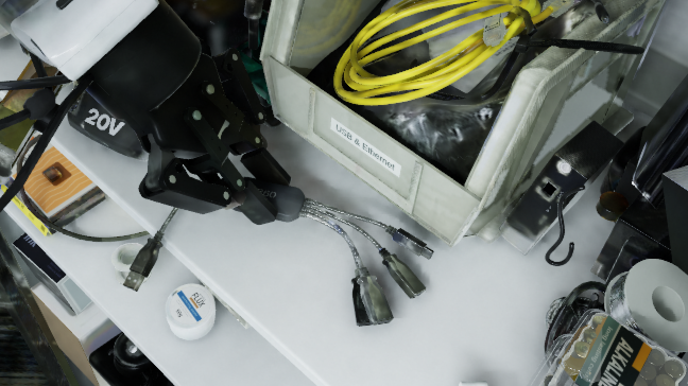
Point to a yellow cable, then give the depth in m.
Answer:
(473, 55), 0.488 m

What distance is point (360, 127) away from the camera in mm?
540

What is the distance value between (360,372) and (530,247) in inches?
6.31

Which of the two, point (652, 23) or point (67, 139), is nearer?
point (652, 23)

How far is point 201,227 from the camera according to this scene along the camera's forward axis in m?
0.580

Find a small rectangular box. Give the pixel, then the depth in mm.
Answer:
[546, 209], 543 mm

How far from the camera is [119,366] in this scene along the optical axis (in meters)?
1.127

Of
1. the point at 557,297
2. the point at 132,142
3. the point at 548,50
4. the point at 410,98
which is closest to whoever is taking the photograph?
the point at 548,50

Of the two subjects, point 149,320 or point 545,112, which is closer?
point 545,112

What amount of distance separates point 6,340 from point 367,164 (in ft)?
3.173

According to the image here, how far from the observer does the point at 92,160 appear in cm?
61.9

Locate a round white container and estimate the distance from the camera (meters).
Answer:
[191, 325], 0.851 meters

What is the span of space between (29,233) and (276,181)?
1.750ft

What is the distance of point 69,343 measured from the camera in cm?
121.3

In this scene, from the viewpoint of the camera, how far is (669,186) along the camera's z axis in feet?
1.506

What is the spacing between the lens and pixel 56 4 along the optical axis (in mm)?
401

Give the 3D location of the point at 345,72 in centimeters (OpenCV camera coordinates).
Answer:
(0.1, -9.0, 57.2)

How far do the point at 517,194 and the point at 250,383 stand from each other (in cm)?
40.0

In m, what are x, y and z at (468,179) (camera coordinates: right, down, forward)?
(0.081, -0.009, 0.498)

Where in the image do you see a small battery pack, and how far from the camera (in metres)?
(603,357), 0.415 metres

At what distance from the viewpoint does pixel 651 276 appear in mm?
472
